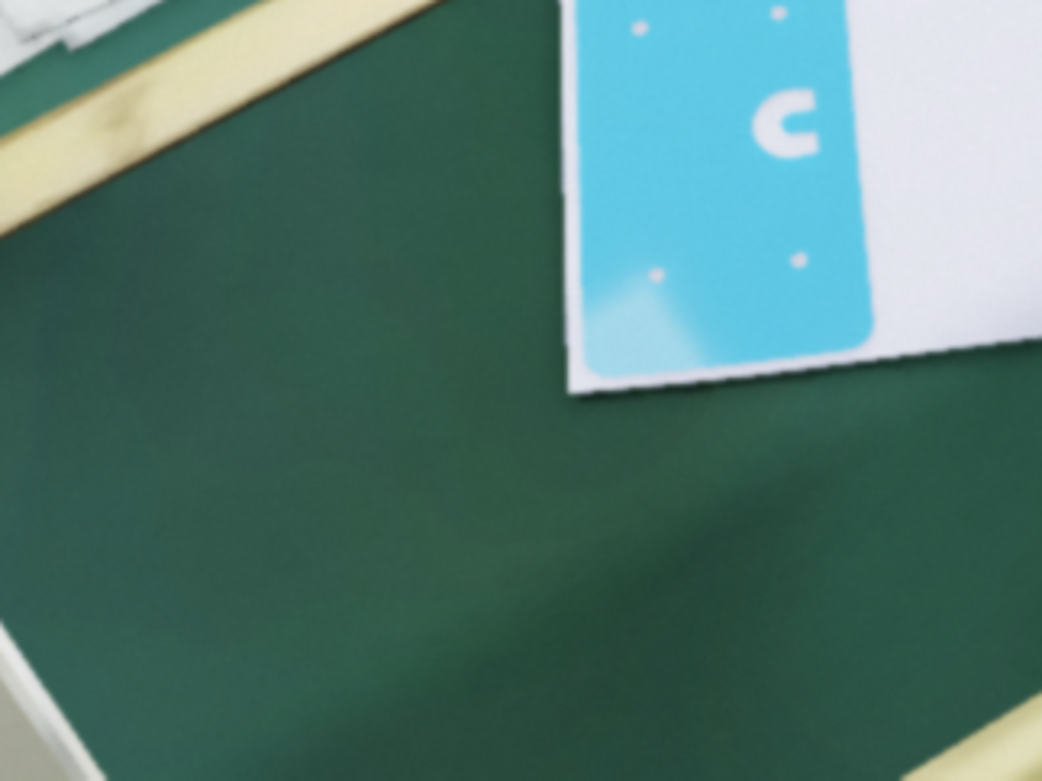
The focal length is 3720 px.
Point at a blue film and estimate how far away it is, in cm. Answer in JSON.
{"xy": [695, 140], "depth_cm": 145.9}
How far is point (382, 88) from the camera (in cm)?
148.7
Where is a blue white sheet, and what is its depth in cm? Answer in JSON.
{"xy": [991, 33], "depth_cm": 148.2}
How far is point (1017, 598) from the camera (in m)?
1.350
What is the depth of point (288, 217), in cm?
145.6
